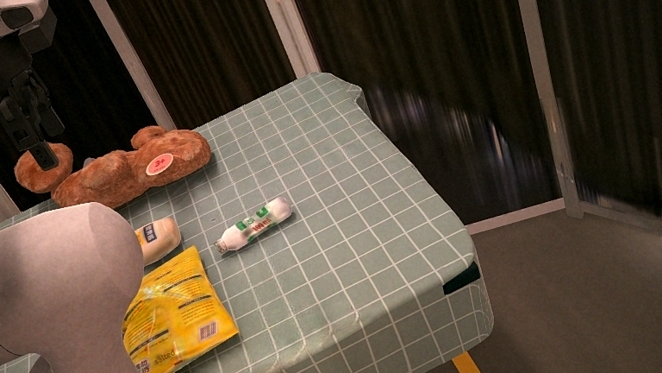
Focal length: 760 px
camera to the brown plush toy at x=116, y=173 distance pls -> Maybe 1.34m.
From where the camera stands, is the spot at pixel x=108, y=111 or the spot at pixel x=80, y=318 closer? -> That would be the spot at pixel x=80, y=318.
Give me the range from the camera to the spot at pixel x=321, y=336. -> It's roughly 1.00m from the lens.
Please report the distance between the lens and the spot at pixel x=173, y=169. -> Somewhere near 1.37m.
